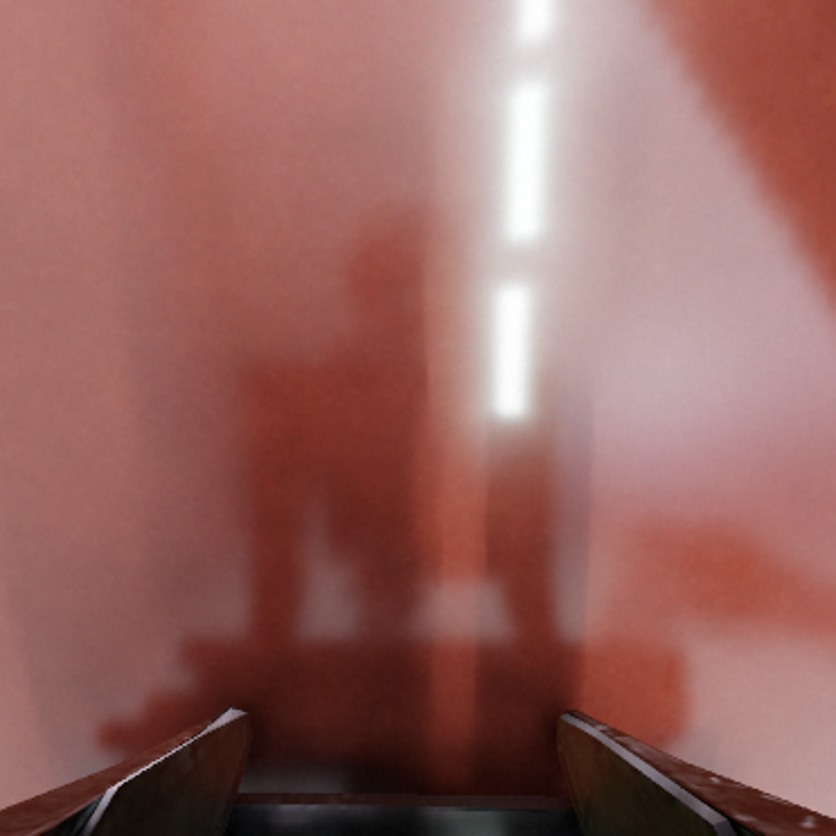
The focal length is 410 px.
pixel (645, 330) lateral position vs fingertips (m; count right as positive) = 0.053
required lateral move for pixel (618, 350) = right
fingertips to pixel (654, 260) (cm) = 12.0
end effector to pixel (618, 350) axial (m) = 0.012
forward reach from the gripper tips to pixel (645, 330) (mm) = 12
